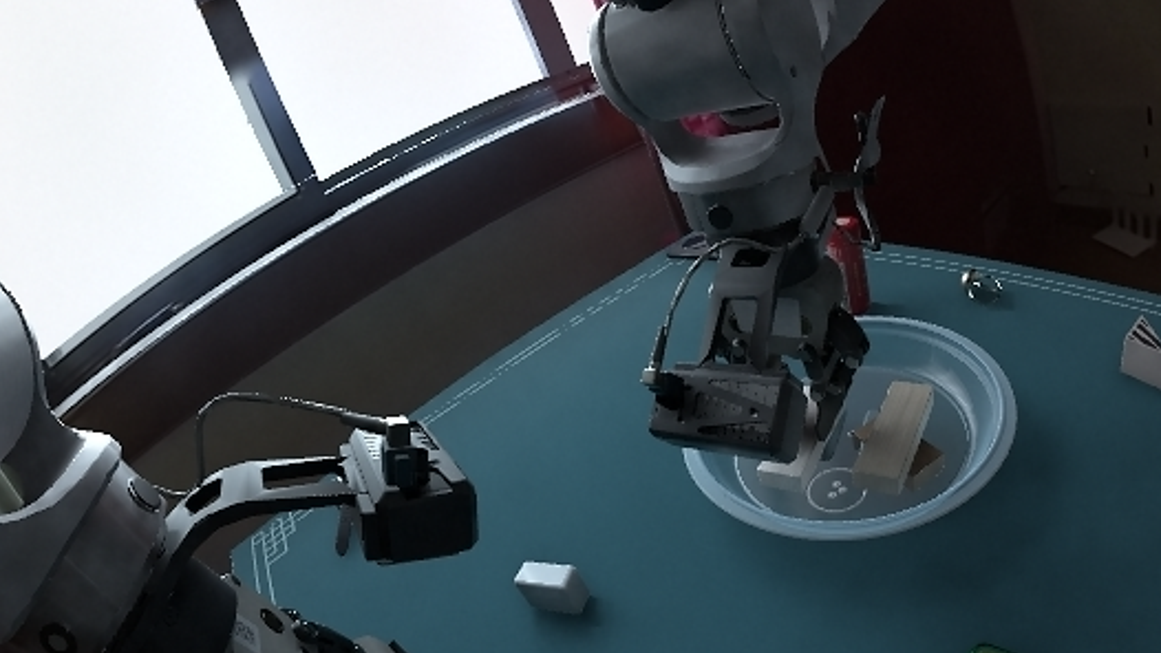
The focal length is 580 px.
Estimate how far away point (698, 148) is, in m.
0.293
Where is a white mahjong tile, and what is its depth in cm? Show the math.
Pixel: (546, 587)
Endpoints: (514, 583), (589, 591)
Size in pixels = sqrt((589 - 514)**2 + (591 - 583)**2) = 75 px
Real size ~ 4.7 cm
Distance from the camera = focal length * real size / size in pixels = 580 * 4.7 / 75 = 36.3 cm
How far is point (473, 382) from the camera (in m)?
0.683
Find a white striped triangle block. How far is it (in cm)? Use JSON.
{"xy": [1137, 362], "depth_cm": 28.8}
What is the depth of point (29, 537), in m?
0.097
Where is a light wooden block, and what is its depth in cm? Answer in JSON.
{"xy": [888, 470], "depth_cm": 30.1}
